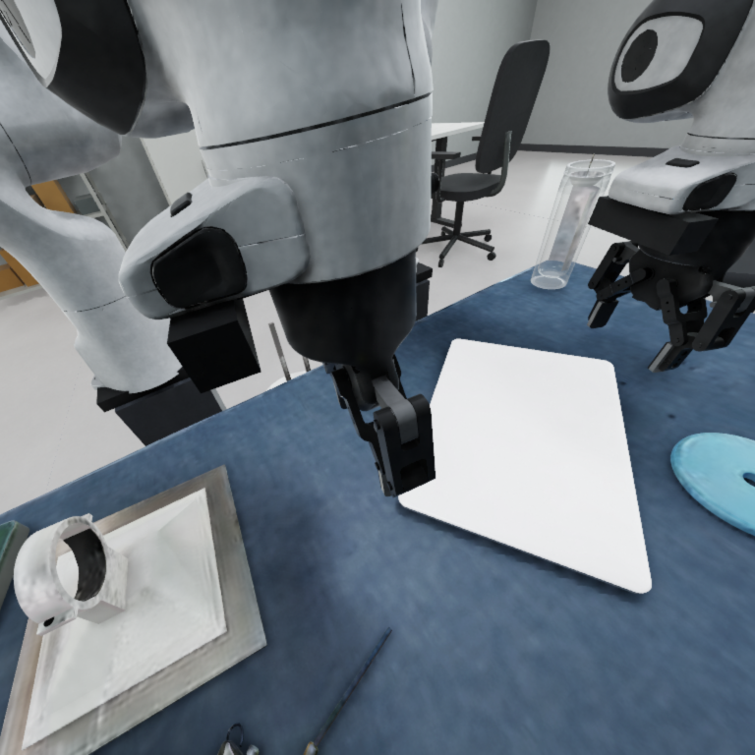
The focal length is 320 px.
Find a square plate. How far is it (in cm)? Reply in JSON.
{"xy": [146, 590], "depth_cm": 27.6}
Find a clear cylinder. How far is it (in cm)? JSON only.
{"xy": [576, 210], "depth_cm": 50.4}
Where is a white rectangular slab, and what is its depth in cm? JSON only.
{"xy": [494, 426], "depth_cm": 36.9}
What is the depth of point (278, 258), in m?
0.11
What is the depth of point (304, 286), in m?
0.13
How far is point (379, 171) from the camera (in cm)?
10.0
